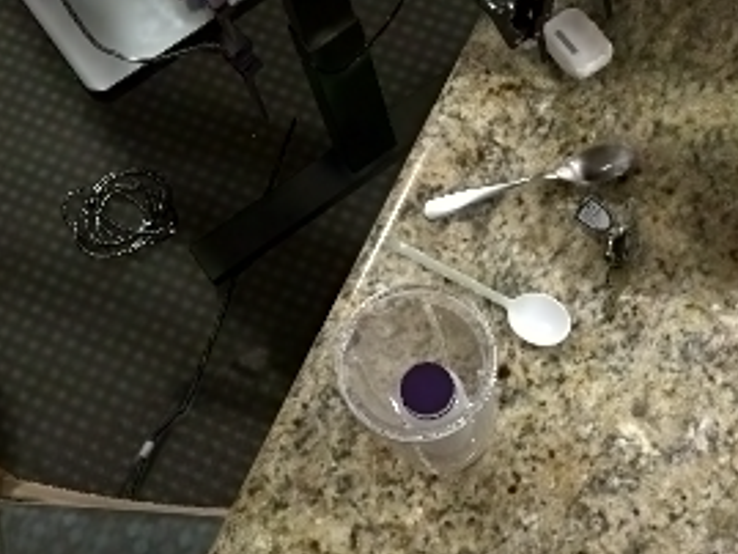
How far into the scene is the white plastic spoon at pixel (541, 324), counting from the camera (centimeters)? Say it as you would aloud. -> One hundred seventeen centimetres.
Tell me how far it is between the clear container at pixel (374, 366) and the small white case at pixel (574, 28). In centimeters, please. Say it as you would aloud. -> Thirty-five centimetres.
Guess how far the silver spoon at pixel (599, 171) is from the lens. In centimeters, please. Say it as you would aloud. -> One hundred twenty-one centimetres.
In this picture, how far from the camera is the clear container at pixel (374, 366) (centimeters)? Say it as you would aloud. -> One hundred seven centimetres.
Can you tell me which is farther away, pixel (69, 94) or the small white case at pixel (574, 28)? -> Pixel (69, 94).
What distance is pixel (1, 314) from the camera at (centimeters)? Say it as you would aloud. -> Two hundred thirty-three centimetres.
